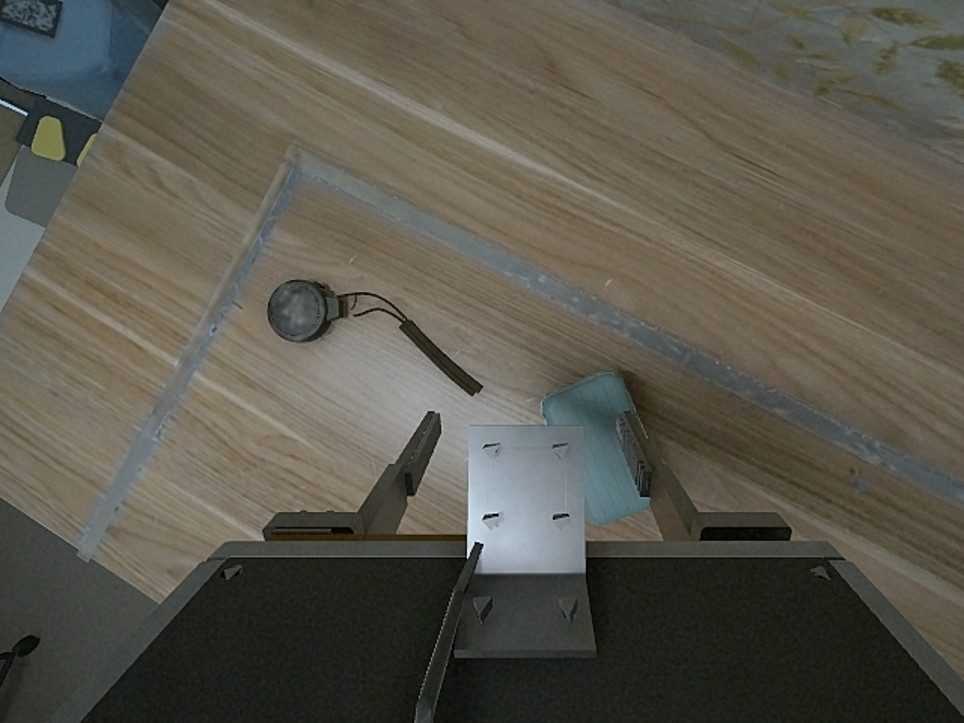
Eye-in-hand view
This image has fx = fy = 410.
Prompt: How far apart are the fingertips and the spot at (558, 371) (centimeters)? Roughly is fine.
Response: ~18 centimetres

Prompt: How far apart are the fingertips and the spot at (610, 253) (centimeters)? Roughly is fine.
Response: ~23 centimetres

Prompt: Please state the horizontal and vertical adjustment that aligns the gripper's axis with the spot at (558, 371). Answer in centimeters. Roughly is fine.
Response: right: 3 centimetres, down: 4 centimetres

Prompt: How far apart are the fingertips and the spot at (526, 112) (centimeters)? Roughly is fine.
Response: ~33 centimetres

